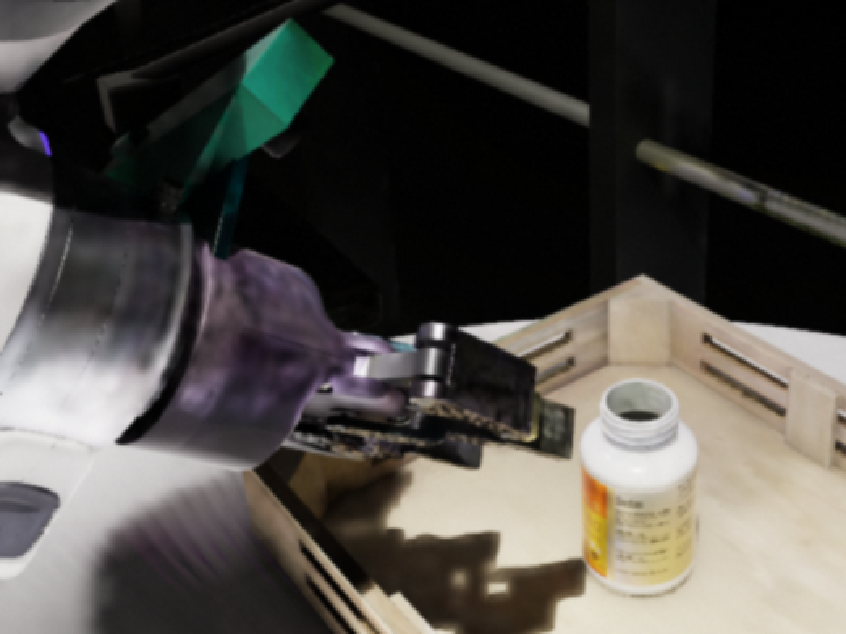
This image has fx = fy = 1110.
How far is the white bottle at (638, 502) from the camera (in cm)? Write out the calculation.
Real span: about 10.2 cm
Edges: (638, 378), (638, 594)
Span in pixels = 594 - 378 = 216 px
Distance from the camera = focal length * real span / span in pixels = 1110 * 10.2 / 216 = 52.4 cm
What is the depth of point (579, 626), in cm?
51.9
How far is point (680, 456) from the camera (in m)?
0.511
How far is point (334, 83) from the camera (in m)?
2.307
